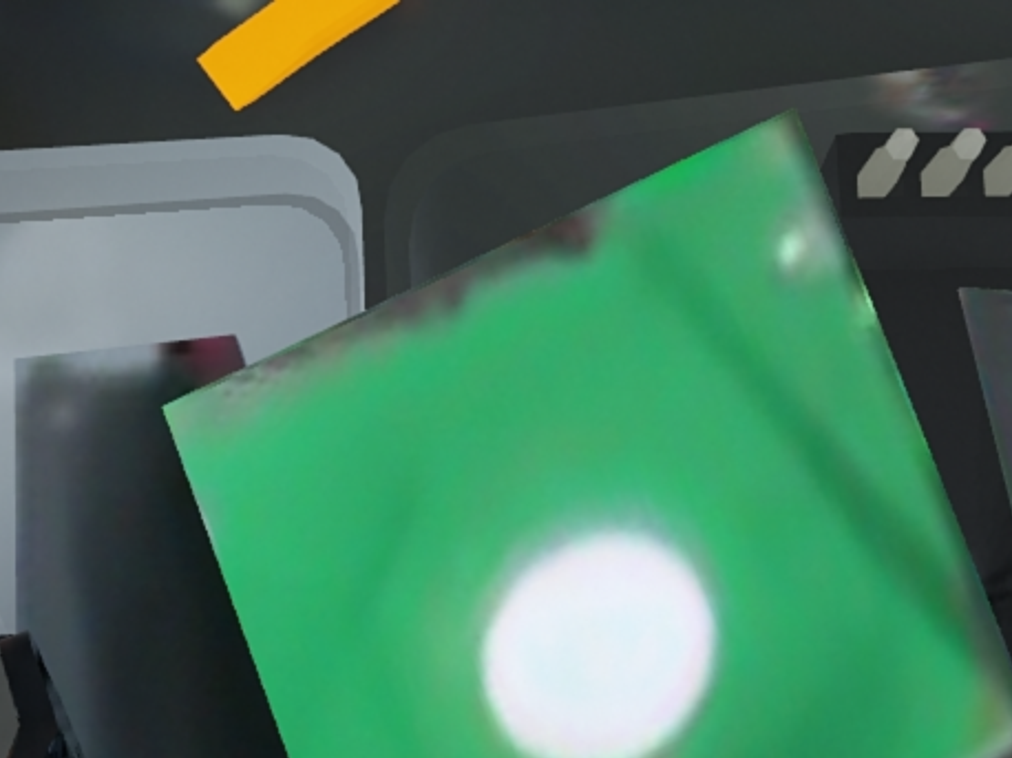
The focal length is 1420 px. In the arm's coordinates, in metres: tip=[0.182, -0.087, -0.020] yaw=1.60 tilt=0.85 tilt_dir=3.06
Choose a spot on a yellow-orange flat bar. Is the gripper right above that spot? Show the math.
Yellow-orange flat bar: pixel (310, 25)
Where the gripper would land: (659, 584)
Offset right in the picture ≈ -0.040 m
Offset up in the picture ≈ 0.083 m
Picture right, in the arm's axes = (cos(yaw), sin(yaw)) = (cos(1.60), sin(1.60)) = (-0.029, 1.000)
Picture up, in the arm's axes = (-sin(yaw), cos(yaw)) = (-1.000, -0.029)
Move = offset right × picture right + offset up × picture up = -0.040 × (-0.029, 1.000) + 0.083 × (-1.000, -0.029) = (-0.082, -0.042) m
Target = tip + move = (0.182, -0.087) + (-0.082, -0.042) = (0.100, -0.129) m
Distance to move = √((-0.082)² + (-0.042)²) = 0.092 m
Lined up (within 0.02 m)? 0.092 ≥ 0.02, so no
